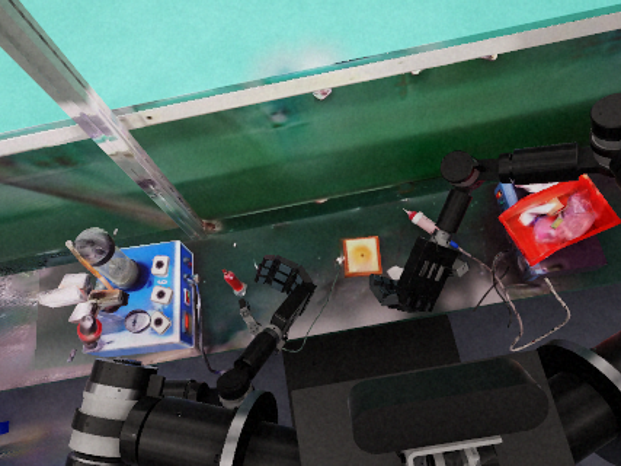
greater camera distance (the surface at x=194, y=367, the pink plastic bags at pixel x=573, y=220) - the surface at x=194, y=367
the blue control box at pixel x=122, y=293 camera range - 0.97 m
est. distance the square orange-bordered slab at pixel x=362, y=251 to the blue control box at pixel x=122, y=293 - 0.60 m
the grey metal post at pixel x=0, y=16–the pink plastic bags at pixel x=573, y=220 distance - 1.18 m
